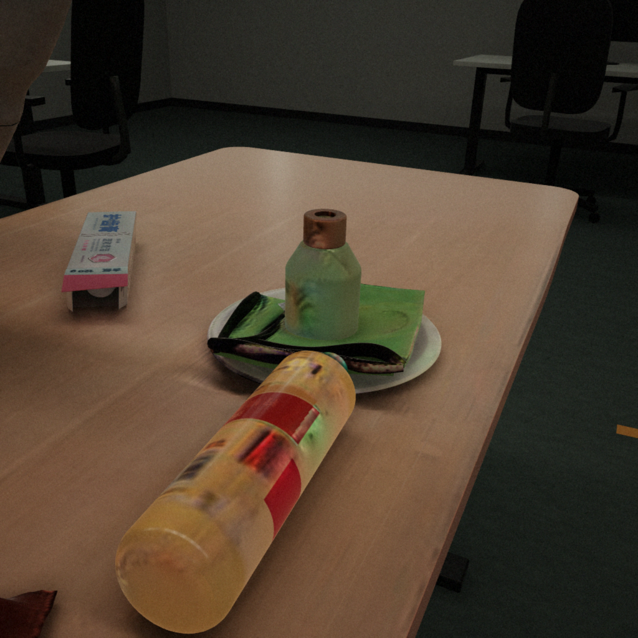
Query: What's the camera depth reading for the yellow bottle at column 210, row 567?
Result: 294 mm.
Query: Please verify whether the lens is less than 700 mm from the translucent bottle at column 314, row 308.
Result: Yes.
Query: How distant is the toothpaste box at column 95, row 248 from the translucent bottle at column 314, row 308?
Result: 274 mm.
Query: Camera distance of the toothpaste box at column 95, row 248?
Result: 683 mm.
Query: How far back from the lens is the point at column 3, row 319?
Result: 621 mm.
Query: Can you measure the yellow bottle at column 210, row 567 to the point at column 76, row 570?
Result: 104 mm.
Query: For this photo, is the point at column 430, row 467 or the point at column 430, row 571 closer to the camera?
Result: The point at column 430, row 571.
Query: Depth to the point at column 135, row 197, please.
Result: 1010 mm.
